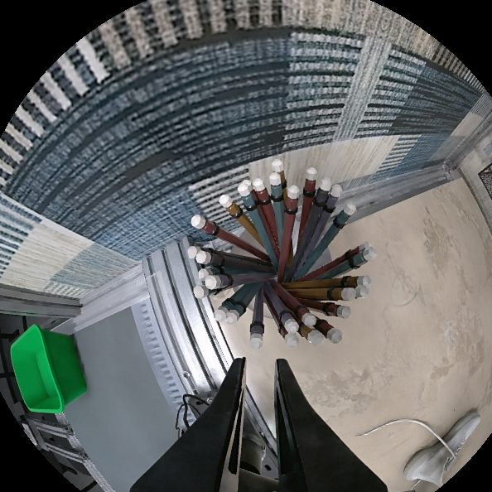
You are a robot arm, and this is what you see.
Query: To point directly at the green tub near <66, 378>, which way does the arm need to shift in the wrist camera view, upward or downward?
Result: down
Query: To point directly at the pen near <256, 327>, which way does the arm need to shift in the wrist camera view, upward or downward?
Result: up
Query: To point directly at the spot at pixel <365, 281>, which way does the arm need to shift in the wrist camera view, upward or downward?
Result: up
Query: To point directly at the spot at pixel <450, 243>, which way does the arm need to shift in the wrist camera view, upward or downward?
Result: up
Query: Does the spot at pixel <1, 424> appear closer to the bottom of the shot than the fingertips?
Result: yes
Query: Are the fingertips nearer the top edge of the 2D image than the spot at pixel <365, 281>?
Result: no
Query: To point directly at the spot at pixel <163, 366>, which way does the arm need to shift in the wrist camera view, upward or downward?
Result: down
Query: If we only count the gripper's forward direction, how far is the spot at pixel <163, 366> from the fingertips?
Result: 4 in
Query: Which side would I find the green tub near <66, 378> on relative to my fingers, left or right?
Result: left
